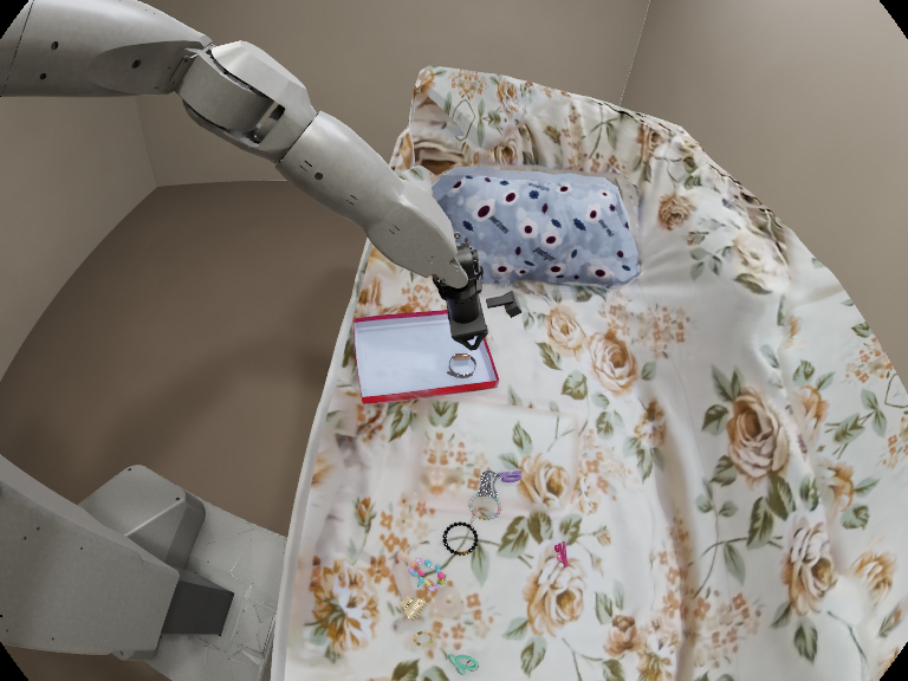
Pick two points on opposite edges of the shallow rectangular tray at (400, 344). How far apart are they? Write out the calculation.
Real size: about 30.0 cm
Edge pixels: (356, 362), (488, 346)
Size in pixels = sqrt((488 - 356)^2 + (362 - 346)^2) = 133 px
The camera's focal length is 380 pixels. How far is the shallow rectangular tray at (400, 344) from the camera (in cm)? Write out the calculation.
Distance = focal length * real size / size in pixels = 380 * 30.0 / 133 = 85.7 cm
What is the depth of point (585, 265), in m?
0.97
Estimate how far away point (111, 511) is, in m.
0.51
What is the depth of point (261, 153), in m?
0.38
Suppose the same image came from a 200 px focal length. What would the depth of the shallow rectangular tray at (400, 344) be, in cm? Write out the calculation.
Distance = focal length * real size / size in pixels = 200 * 30.0 / 133 = 45.1 cm
